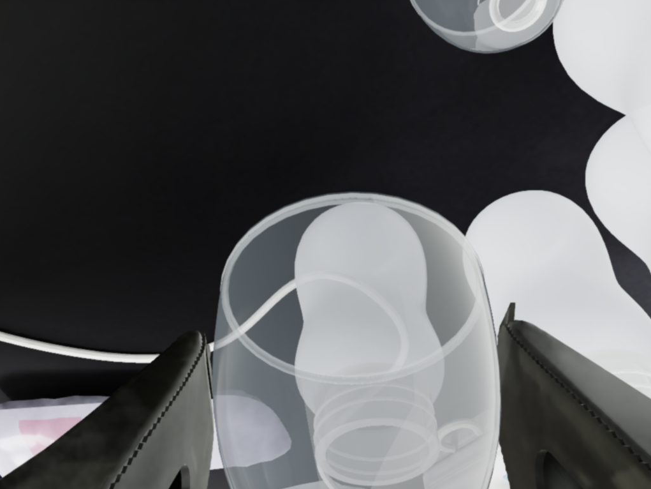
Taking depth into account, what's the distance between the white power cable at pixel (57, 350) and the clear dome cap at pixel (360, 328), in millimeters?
257 millimeters
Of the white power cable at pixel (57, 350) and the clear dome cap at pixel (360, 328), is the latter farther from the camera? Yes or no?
no
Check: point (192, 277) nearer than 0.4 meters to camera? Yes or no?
yes
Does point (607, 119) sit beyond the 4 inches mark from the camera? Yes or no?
yes
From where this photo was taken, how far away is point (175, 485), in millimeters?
72 millimeters
